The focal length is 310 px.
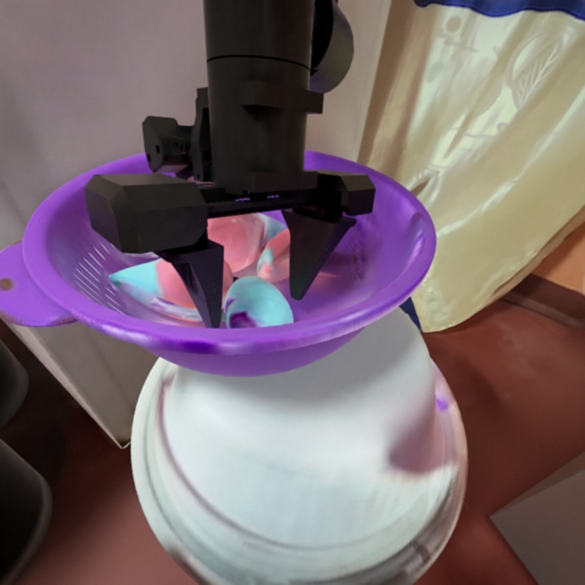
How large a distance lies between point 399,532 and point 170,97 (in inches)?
18.25

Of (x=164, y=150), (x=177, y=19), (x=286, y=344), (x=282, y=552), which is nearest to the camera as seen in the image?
(x=286, y=344)

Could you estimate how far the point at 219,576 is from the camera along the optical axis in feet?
0.751

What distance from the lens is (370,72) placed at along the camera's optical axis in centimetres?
65.7

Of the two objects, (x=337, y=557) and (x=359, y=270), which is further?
(x=359, y=270)

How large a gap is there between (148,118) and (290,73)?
9.9 centimetres

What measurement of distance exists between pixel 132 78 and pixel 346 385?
1.120ft

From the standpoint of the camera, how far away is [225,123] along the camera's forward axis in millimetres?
166

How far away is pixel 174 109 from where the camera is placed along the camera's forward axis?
347 millimetres

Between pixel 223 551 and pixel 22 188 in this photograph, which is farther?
pixel 22 188

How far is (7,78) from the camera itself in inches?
9.15

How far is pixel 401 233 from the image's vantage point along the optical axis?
25.2 centimetres

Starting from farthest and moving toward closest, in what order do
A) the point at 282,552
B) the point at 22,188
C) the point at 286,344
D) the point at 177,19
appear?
the point at 177,19, the point at 22,188, the point at 282,552, the point at 286,344

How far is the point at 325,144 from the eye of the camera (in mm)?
641

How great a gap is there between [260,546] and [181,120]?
0.418 metres

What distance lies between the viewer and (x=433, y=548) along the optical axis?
24.5 cm

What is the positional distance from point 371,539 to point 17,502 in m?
0.492

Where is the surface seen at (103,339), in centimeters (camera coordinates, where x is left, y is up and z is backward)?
(24.7, -6.1, -41.1)

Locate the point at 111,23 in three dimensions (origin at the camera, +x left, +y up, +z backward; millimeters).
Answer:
(154, 229, -268)

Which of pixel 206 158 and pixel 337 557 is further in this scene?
pixel 337 557

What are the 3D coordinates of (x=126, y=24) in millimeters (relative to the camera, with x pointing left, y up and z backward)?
(146, 236, -277)

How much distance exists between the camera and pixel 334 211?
240 millimetres

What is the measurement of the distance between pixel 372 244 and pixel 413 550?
0.254m
